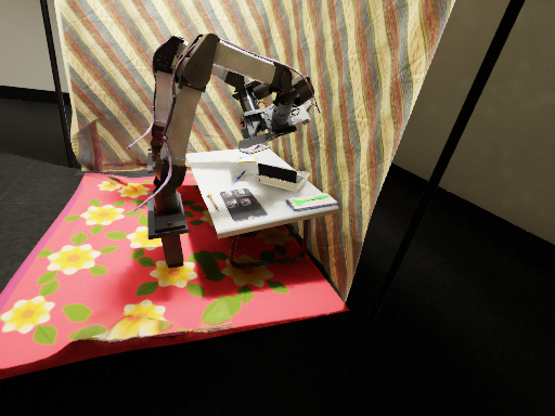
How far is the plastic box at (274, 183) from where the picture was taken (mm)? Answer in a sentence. Judging by eye, the plastic box at (274, 183) is 1006 mm from the camera.
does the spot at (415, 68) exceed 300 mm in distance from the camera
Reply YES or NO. YES
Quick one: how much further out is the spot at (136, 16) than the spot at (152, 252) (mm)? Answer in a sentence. Depth-wise, the spot at (136, 16) exceeds the spot at (152, 252) by 266 mm.
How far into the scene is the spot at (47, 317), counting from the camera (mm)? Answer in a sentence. The spot at (47, 317) has a depth from the camera of 652 mm.
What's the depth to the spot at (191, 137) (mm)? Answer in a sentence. From where the picture was taken, the spot at (191, 137) is about 1481 mm away.
